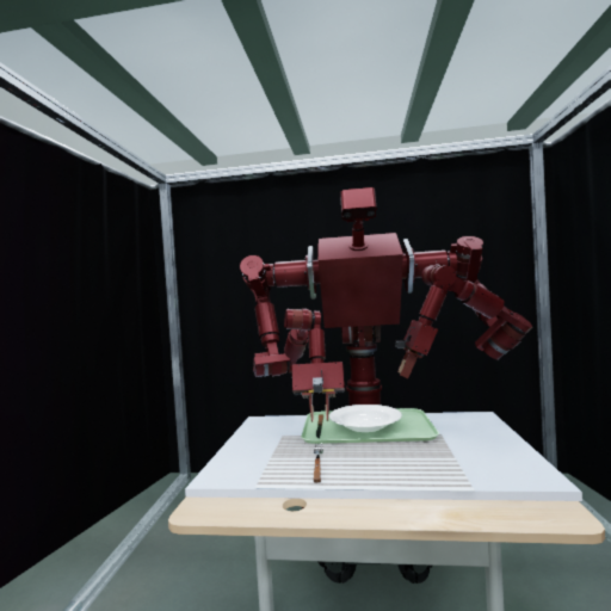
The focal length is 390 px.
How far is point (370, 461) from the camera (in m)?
0.931
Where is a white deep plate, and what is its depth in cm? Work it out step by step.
Position in the image: (357, 418)
Edge pixels: (329, 418), (400, 418)
Size in pixels = 400 - 329 = 71 px
Real size: about 20.6 cm
Distance from the camera = focal length * real size / size in pixels = 390 * 20.6 / 71 = 113.2 cm
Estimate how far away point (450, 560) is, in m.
1.148
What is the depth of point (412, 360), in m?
1.045
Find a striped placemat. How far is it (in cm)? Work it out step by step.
Position in the image: (357, 471)
Edge pixels: (269, 460), (457, 463)
Size in pixels = sqrt((457 - 269)^2 + (463 - 460)^2) = 188 px
Real size: about 44.9 cm
Distance from the camera = focal length * real size / size in pixels = 390 * 44.9 / 188 = 93.1 cm
